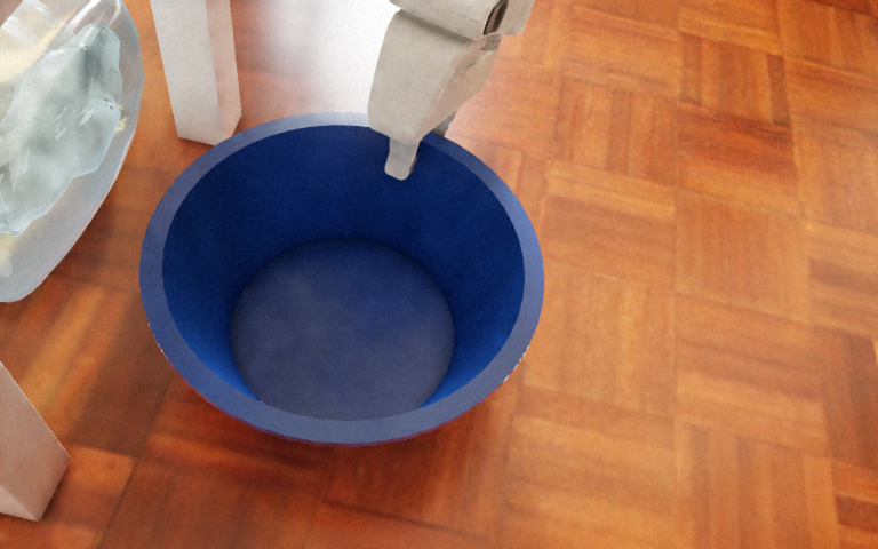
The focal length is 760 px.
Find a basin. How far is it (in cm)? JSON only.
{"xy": [439, 270], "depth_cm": 62.3}
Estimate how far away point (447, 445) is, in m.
0.558
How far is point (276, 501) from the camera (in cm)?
51.8
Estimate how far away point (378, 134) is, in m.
0.584
